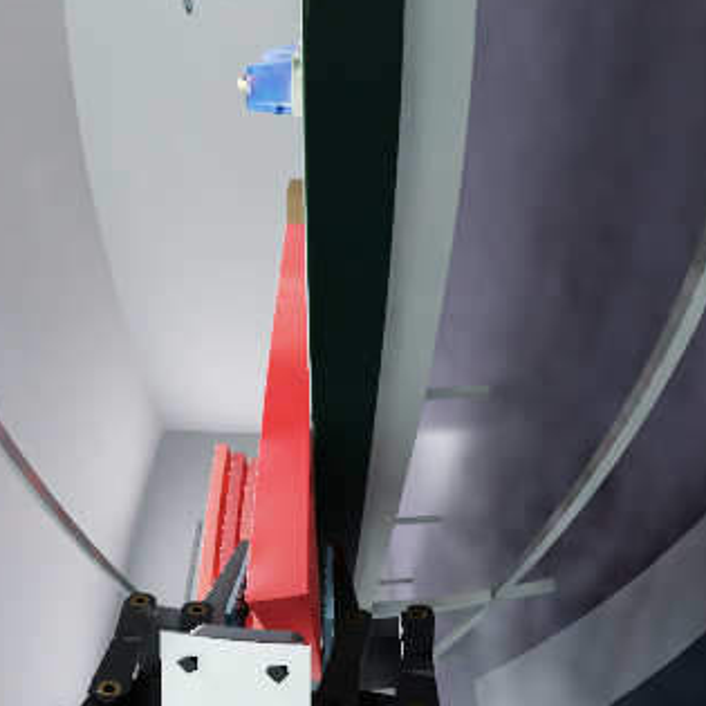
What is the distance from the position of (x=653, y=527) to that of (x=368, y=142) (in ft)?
3.639

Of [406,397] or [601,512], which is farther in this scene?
[601,512]

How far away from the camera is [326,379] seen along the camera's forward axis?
0.587 feet

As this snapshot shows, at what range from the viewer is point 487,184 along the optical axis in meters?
1.863

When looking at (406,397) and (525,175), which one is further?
(525,175)

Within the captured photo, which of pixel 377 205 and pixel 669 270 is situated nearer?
pixel 377 205

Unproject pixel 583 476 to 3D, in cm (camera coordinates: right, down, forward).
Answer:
(46.5, 26.0, 80.8)

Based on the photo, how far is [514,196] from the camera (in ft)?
5.225

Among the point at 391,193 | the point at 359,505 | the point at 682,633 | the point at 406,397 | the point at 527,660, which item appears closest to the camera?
the point at 391,193

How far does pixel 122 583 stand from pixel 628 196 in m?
1.969

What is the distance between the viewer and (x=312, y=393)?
18.4 cm

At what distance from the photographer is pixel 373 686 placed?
12.4 centimetres

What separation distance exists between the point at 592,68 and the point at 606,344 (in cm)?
75.7

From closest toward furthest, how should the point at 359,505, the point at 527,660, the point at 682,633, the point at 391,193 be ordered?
the point at 391,193 → the point at 359,505 → the point at 682,633 → the point at 527,660

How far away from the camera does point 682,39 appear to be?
0.582 m

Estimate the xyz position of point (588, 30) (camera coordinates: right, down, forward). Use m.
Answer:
(0.680, -0.864, 0.893)

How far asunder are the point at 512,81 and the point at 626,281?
1000 mm

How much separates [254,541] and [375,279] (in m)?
0.104

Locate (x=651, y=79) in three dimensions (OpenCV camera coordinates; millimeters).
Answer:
(694, -585, 721)

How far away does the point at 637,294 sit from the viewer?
0.923 metres

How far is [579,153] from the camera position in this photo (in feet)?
3.597

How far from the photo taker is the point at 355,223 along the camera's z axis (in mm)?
135

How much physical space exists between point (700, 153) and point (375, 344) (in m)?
0.912
